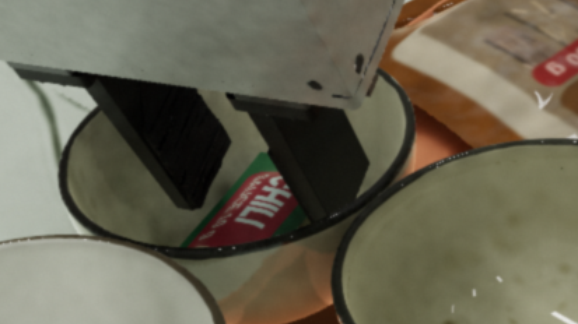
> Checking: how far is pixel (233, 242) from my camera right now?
57.2 cm
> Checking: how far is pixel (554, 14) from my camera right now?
66.9 cm
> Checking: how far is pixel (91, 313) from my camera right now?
50.7 cm
